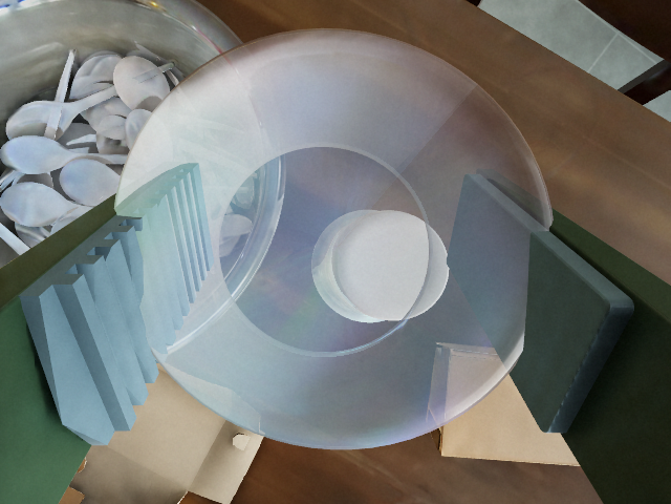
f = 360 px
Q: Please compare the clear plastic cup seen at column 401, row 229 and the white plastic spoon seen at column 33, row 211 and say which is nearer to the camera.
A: the clear plastic cup
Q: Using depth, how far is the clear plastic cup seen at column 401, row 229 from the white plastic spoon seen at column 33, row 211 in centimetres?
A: 39.8 centimetres
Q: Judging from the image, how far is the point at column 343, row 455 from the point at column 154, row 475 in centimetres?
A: 19.3 centimetres
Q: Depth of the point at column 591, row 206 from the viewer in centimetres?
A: 40.1 centimetres
